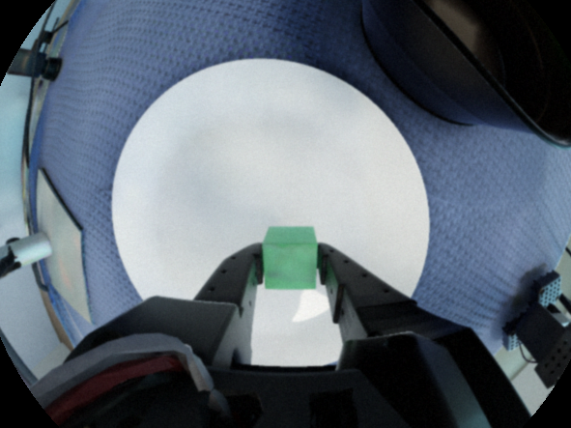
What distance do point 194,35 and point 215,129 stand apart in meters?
0.087

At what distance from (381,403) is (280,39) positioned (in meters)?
0.171

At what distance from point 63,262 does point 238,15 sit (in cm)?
38.9

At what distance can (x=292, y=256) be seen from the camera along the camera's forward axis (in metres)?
0.078

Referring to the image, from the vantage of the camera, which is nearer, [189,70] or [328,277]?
[328,277]

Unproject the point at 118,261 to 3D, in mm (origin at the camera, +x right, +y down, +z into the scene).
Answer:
(-181, 52, 185)

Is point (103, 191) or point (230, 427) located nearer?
point (230, 427)

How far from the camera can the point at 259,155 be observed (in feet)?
0.448

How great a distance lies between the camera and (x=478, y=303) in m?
0.143

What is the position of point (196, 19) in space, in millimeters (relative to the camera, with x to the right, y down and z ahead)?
(-73, -156, 116)

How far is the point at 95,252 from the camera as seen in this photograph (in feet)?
0.624

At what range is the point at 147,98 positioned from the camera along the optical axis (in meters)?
0.136

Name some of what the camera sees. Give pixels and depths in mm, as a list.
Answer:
- green cube (294, 251): 77 mm

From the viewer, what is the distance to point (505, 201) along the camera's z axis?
0.387ft

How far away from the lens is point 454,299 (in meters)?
0.145

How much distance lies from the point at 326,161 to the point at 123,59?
214 mm

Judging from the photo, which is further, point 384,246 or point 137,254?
point 137,254

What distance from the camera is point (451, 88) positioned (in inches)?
2.56
